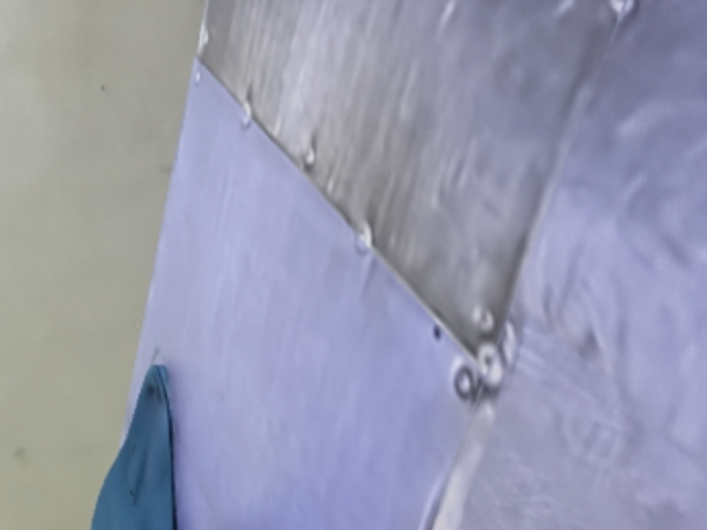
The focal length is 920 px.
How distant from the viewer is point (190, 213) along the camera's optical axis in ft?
1.92

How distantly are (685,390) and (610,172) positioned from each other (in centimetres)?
6.4

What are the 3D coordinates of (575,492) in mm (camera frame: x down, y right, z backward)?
(66, 65, -274)

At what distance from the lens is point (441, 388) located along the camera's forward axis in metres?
0.34

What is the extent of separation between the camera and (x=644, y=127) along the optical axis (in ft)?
0.82

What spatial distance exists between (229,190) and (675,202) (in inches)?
12.87

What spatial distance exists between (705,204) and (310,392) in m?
0.24

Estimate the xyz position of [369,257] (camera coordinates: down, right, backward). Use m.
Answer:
(-0.004, 0.007, -0.383)

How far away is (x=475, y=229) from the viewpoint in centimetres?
31.8

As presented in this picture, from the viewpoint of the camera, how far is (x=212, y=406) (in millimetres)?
541

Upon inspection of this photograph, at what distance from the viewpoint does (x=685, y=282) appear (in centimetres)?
23.8

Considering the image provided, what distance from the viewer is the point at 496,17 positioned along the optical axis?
30.9cm

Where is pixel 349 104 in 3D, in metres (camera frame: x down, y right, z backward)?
(-0.071, -0.002, -0.401)

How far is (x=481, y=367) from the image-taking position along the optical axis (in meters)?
0.31

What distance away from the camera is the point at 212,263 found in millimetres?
547
